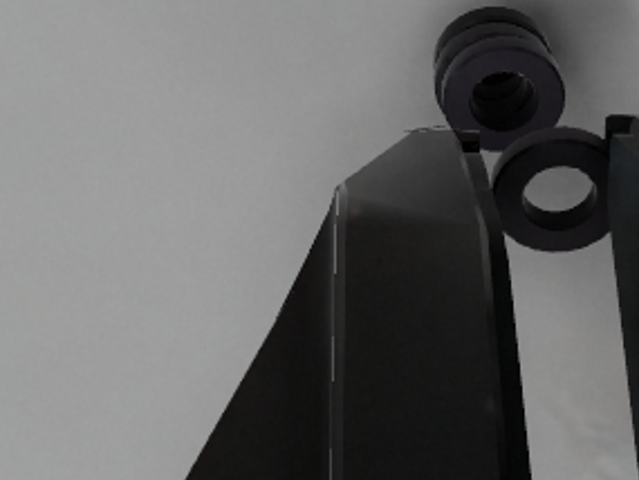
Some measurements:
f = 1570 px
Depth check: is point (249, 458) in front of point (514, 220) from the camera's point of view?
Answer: yep
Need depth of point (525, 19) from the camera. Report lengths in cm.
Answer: 12.3 centimeters
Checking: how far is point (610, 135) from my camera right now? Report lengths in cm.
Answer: 10.6 centimeters
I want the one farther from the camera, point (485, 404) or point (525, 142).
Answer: point (525, 142)
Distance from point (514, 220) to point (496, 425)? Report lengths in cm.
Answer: 4.5 centimeters
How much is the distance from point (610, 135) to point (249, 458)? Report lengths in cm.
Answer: 4.3 centimeters
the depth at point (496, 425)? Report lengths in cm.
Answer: 6.6 centimeters
